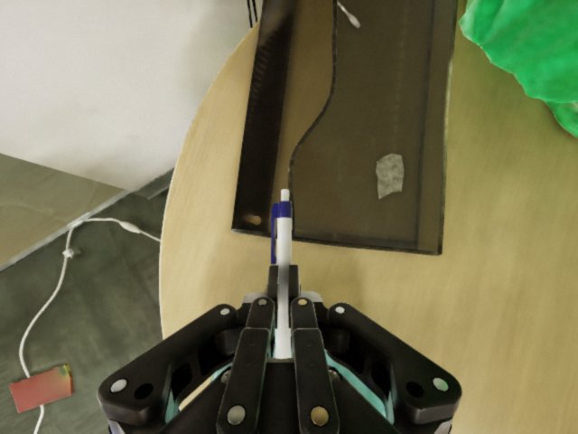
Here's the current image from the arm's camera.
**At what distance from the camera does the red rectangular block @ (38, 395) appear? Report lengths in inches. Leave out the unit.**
38.8

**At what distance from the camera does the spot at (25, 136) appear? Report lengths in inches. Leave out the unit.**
20.7

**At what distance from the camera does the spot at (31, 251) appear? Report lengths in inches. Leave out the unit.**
40.8

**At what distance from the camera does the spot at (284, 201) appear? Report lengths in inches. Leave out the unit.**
7.1

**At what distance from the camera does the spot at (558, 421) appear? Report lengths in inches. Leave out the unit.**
11.0

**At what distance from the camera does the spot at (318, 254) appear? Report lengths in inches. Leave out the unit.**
11.8

